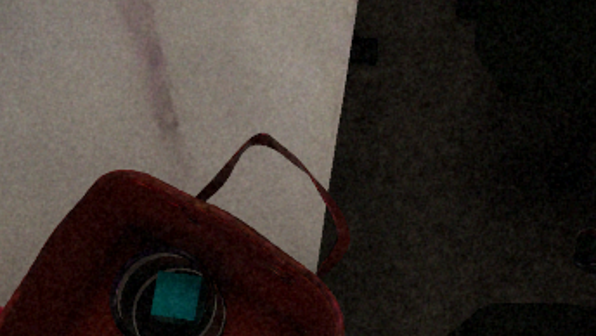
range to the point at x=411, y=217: 1.89 m
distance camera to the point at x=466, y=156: 1.91 m
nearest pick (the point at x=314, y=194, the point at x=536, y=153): the point at x=314, y=194
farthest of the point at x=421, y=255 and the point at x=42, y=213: the point at x=421, y=255
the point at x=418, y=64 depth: 1.95 m
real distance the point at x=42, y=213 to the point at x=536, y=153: 0.95 m
